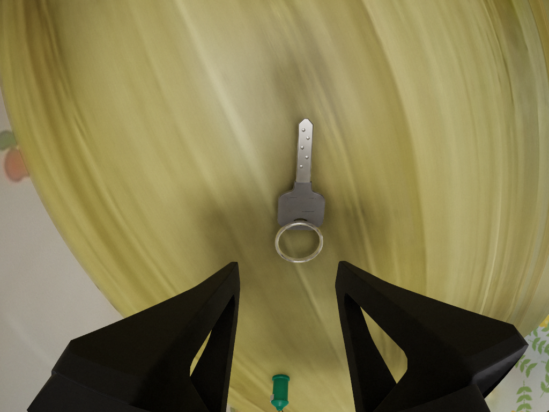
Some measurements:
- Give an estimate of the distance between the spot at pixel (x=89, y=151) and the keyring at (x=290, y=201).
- 13.3cm
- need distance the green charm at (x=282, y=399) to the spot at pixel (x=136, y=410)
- 23.0cm
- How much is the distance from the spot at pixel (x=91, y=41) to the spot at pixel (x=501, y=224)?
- 32.4cm
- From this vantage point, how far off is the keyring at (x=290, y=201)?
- 13.0cm
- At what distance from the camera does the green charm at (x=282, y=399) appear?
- 18.2cm
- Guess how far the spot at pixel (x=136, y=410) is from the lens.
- 2.0cm
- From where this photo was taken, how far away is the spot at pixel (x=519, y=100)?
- 9.8cm
